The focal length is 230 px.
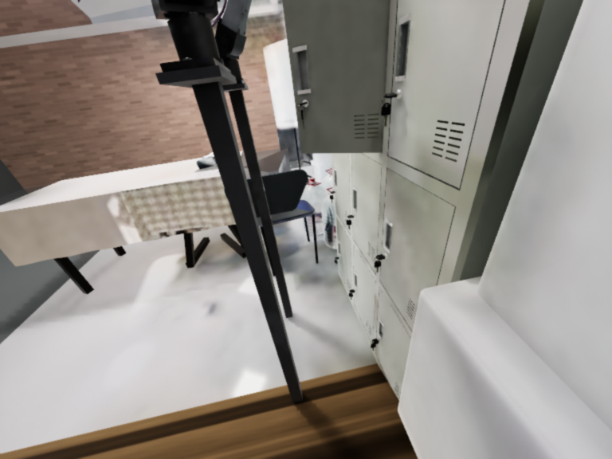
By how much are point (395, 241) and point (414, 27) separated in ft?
1.552

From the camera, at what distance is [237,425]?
0.894m

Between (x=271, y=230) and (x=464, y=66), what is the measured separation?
85.0cm

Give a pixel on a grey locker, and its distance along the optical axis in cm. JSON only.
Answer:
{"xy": [368, 182], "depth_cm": 77.7}

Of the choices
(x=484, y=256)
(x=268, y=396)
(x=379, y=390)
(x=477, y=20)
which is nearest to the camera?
(x=477, y=20)

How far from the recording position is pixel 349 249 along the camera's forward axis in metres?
1.203

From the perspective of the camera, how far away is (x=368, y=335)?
3.743 feet

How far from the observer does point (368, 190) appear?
0.790m

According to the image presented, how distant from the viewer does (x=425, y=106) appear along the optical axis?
17.12 inches

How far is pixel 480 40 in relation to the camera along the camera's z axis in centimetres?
30.5

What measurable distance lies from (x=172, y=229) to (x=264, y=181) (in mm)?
810

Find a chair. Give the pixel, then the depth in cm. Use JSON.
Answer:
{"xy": [288, 188], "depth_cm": 126.5}

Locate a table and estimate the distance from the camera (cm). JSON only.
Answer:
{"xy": [70, 204], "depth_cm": 138.4}

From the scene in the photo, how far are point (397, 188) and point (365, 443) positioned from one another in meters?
0.823

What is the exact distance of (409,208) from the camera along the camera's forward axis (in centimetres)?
55.3

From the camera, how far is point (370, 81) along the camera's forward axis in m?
0.569

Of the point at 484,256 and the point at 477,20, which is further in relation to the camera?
the point at 484,256

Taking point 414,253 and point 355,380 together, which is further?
point 355,380

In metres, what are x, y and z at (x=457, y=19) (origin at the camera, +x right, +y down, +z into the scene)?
(0.220, -0.306, 0.335)

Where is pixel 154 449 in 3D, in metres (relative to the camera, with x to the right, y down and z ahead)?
(-0.562, 0.820, 0.854)
